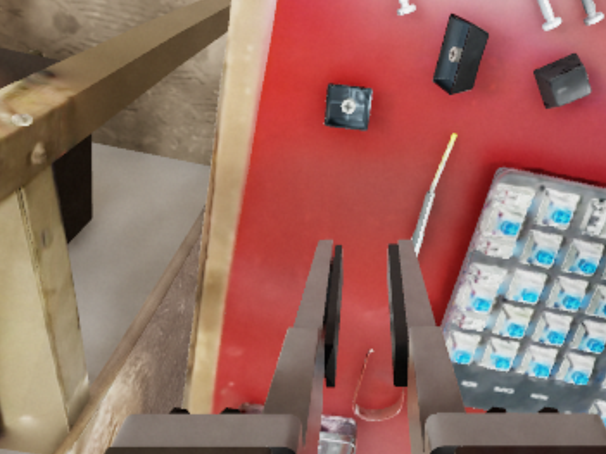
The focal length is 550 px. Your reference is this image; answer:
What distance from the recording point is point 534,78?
8.29 inches

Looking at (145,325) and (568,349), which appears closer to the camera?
(568,349)

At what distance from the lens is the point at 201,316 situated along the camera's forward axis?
0.291 meters

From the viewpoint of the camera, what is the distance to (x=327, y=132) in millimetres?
233

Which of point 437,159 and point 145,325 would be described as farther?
point 145,325

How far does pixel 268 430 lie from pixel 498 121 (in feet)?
0.591

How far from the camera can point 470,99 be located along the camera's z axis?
0.716 ft

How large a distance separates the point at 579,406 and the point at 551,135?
0.141 metres

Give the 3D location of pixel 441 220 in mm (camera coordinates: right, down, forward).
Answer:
(65, -3, 247)

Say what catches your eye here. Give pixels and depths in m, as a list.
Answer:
- precision screwdriver (429, 195): 0.237 m
- keycap (570, 85): 0.200 m

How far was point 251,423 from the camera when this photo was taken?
0.084 meters

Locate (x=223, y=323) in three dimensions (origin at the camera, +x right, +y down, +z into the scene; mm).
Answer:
(-39, 49, 292)

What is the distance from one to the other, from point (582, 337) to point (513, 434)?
0.193 m

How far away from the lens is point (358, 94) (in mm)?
218

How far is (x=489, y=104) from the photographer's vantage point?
0.716 feet

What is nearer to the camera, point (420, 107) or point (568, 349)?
point (420, 107)

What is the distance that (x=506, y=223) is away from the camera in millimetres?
217

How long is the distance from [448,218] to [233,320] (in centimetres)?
12.2
